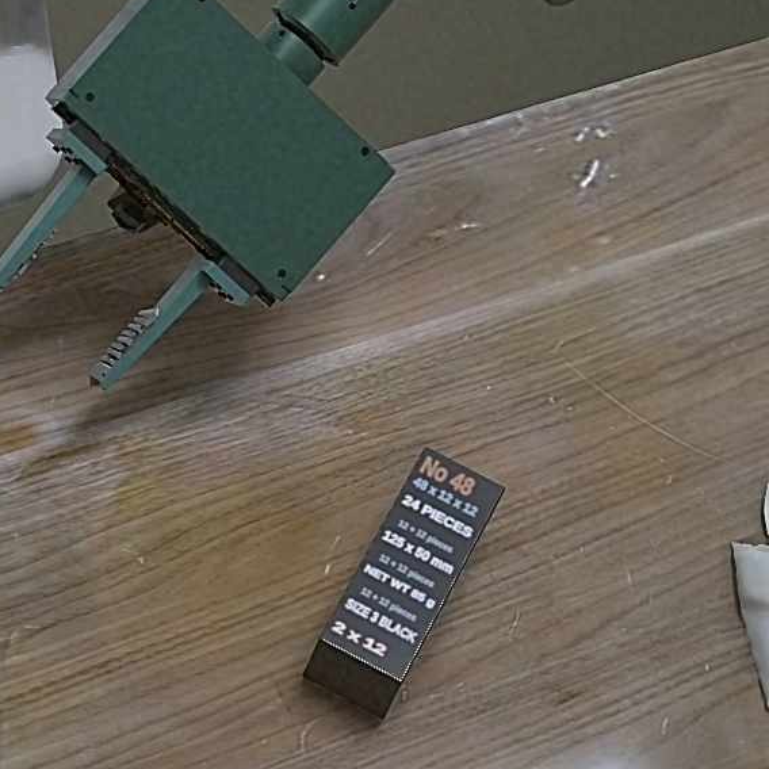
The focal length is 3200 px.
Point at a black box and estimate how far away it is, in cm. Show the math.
Pixel: (439, 493)
Edge pixels: (341, 698), (464, 466)
Span in the image = sqrt((464 - 341)^2 + (698 - 466)^2) = 263 px
Physical span ≈ 13.5 cm
Distance from the camera = focal length * physical span / span in the image = 3200 * 13.5 / 263 = 164.3 cm
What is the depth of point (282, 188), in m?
1.566
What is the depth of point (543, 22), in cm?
298.5
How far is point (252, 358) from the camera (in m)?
1.661
